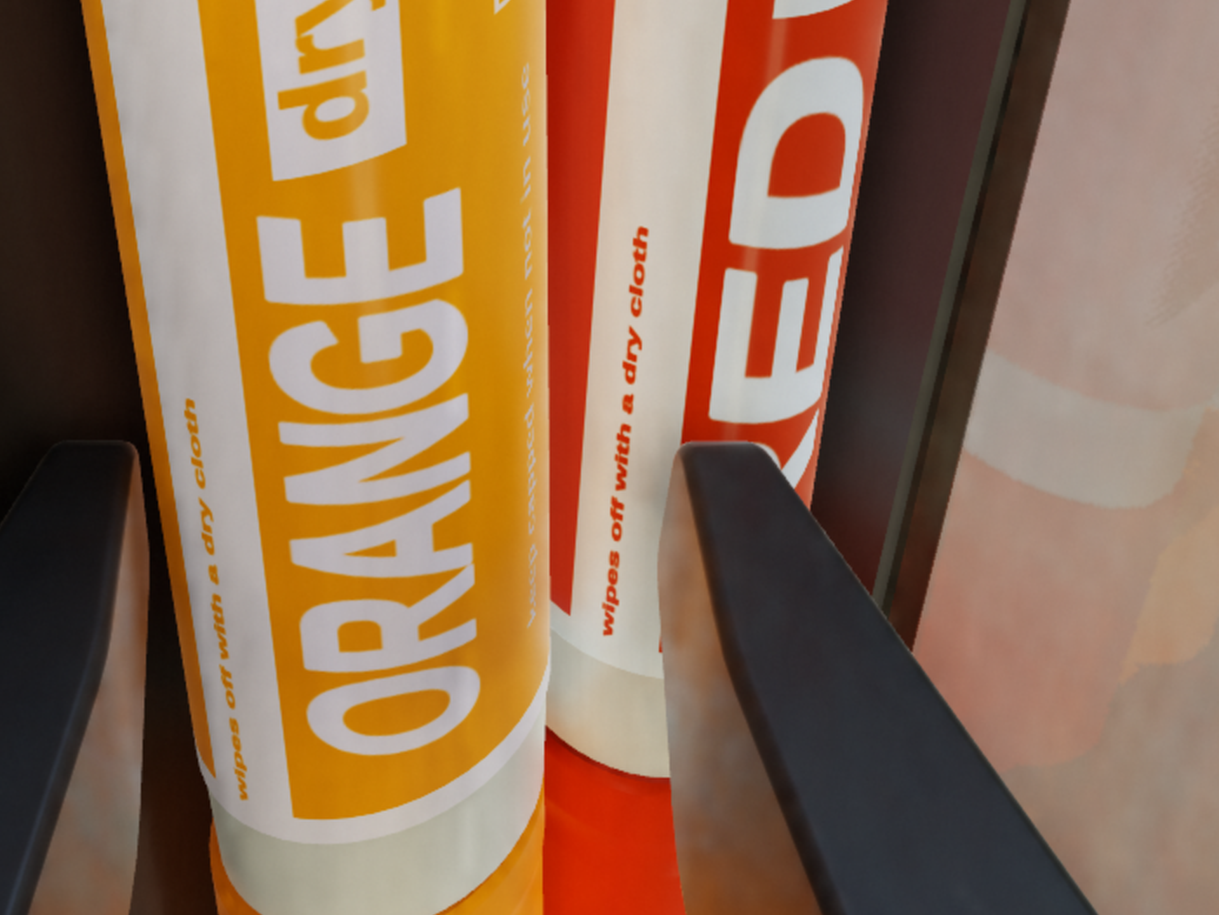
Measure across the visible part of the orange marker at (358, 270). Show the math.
Physical size ≈ 1.9 cm
Endpoints: (123, 272), (547, 269)
Size in pixels = √((547 − 123)² + (272 − 269)²) = 424 px
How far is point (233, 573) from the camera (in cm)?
9.7
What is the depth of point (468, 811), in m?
0.109
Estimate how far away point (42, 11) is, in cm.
9.3
